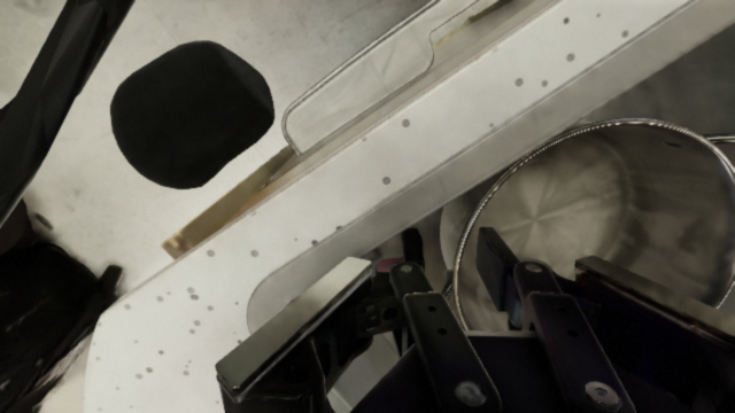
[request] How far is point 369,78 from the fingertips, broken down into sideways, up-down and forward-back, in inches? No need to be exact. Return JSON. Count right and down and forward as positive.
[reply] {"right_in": -2, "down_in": -3, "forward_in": 4}
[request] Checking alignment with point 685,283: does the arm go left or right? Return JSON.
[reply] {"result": "right"}
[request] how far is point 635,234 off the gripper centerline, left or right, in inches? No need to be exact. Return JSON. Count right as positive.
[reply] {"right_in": 5}
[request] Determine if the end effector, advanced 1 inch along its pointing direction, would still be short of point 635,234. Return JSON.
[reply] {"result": true}
